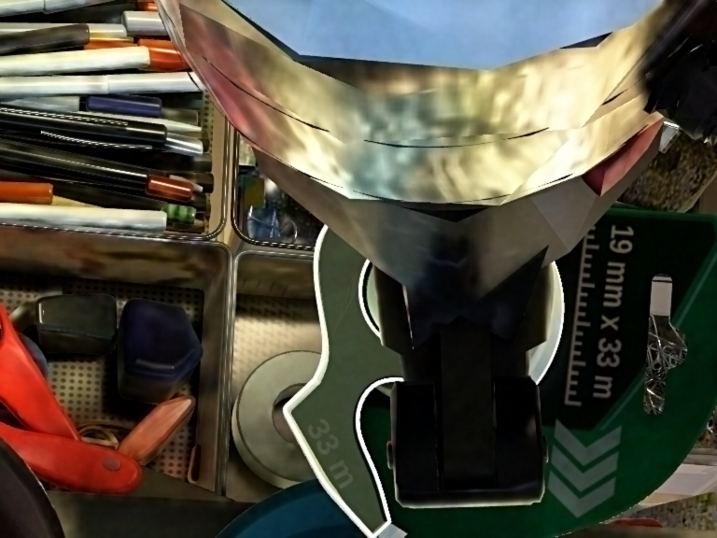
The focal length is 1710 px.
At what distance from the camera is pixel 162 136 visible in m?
0.726

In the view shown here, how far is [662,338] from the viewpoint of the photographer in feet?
2.420

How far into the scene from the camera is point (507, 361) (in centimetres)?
35.4

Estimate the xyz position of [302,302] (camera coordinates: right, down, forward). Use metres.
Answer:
(-0.025, 0.014, 0.749)

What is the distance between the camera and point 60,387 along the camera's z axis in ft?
2.340

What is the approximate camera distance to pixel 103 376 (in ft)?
2.357

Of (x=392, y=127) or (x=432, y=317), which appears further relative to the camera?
(x=432, y=317)

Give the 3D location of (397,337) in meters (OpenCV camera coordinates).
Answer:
(0.008, 0.014, 0.349)

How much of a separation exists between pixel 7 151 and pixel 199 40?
500 mm

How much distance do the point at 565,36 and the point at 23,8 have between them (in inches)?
22.04

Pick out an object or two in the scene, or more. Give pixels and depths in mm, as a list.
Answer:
- dark blue block (143, 352): 689 mm
- pen (35, 157): 706 mm
- peach eraser (144, 433): 691 mm

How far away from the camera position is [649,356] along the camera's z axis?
0.740 meters

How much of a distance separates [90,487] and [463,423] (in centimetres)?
37.1

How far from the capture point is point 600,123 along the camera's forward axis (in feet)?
0.736

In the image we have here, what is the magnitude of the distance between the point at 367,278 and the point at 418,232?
0.143m

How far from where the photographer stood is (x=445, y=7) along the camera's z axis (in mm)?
186

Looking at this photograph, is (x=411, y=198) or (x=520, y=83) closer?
(x=520, y=83)

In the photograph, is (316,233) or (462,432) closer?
(462,432)
